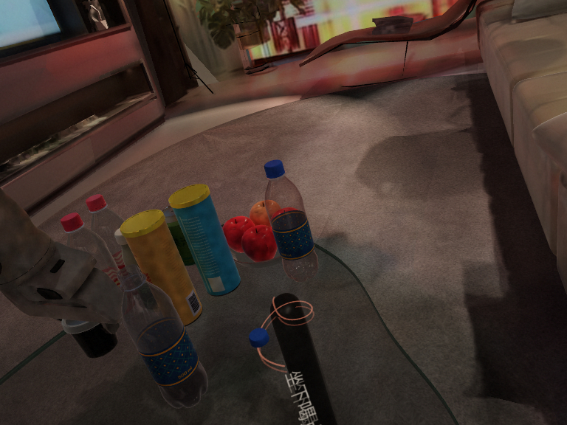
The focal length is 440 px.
Tell which is farther away: pixel (29, 231) or pixel (439, 290).
pixel (439, 290)
The red apple at (258, 237) is how far from the camera? (Unit: inches) Number only.
32.5
camera to the blue bottle cap at (258, 339) distance pls
(Unit: inches) Number only.
26.6
Roughly how far is the chips can at (209, 242) from the red apple at (258, 237) in the actual scene? (Unit: inches) Number only.
4.0
So how far away from us is the black cup at (94, 341) in this picture? (Unit: inches) Number only.
26.0
Estimate the distance from the camera to the chips can at (209, 242). (Unit: inches) Number only.
30.2
